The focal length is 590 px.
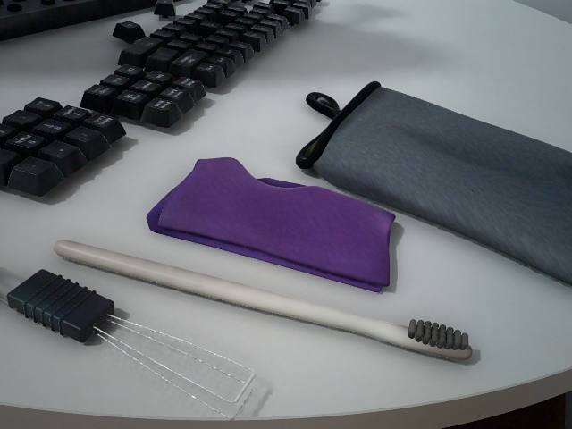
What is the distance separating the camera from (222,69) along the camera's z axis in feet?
1.324

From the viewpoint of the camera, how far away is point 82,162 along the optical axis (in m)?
0.293

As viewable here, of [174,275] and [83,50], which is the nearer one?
[174,275]

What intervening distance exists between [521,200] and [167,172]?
0.577 feet

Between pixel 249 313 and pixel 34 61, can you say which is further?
pixel 34 61

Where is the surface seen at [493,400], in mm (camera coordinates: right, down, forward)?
(76, 68, 218)

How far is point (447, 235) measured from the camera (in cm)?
29.0

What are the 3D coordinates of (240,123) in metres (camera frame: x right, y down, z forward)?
(-0.028, -0.056, 0.364)

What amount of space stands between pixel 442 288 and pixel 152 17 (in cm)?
37.2

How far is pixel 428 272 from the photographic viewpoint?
265 millimetres

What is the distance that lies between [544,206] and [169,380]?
189mm

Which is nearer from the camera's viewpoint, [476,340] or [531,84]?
[476,340]

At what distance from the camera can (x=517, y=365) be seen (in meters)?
0.224

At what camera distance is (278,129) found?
364 mm

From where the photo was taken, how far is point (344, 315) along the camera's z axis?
22.5cm

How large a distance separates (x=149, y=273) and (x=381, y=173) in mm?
127

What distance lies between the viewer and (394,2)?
64.9 centimetres
